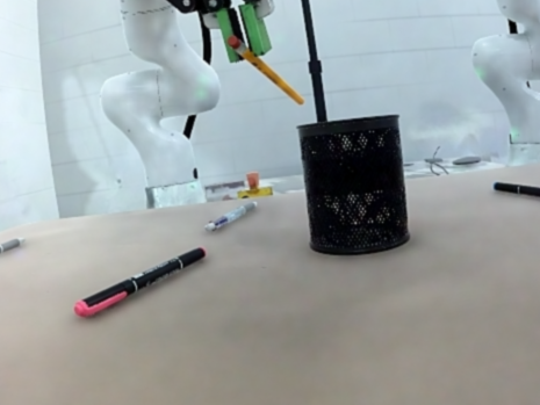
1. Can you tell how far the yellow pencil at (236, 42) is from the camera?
About 10.3 in.
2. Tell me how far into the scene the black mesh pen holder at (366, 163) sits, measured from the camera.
About 12.0 in.
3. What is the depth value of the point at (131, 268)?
About 13.9 in.
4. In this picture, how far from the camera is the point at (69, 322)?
About 9.5 in.
